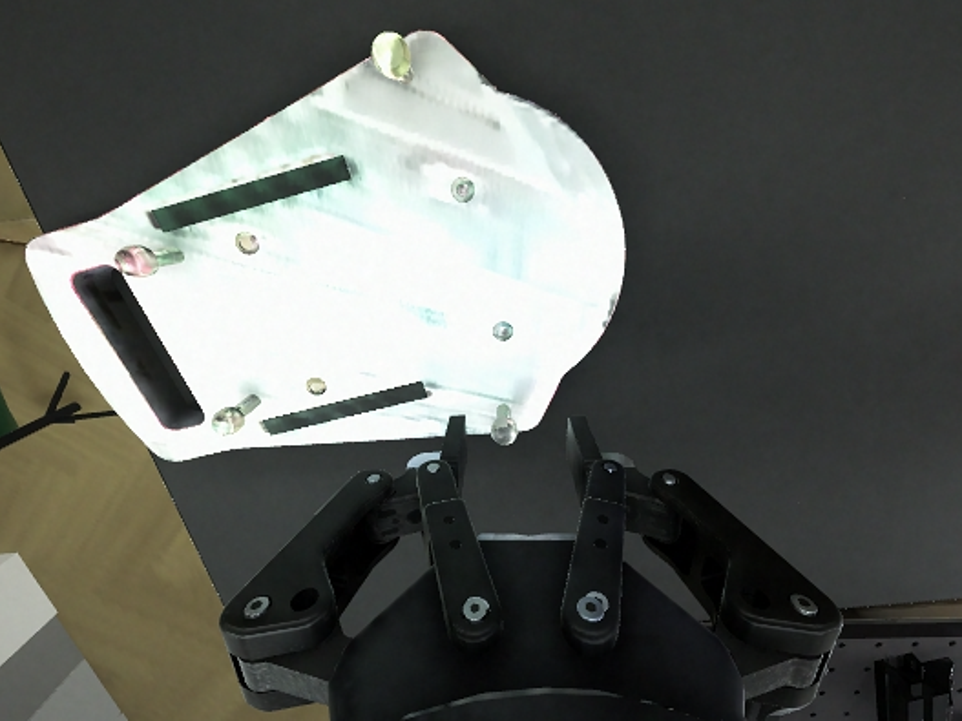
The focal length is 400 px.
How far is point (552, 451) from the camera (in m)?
0.258
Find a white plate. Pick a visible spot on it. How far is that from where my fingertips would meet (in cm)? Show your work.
Where the fingertips would meet: pixel (517, 434), depth ≈ 18.9 cm
White plate: pixel (391, 272), depth ≈ 19.4 cm
Ahead = object depth - fingertip depth = 19.4 - 18.9 = 0.5 cm
Right of the fingertips ≈ -6.0 cm
Down from the fingertips ≈ -7.6 cm
Total distance = √(ahead² + right² + down²) = √(0.5² + (-6.0)² + (-7.6)²) = 9.7 cm
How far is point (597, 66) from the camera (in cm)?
18.5
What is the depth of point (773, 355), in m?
0.238
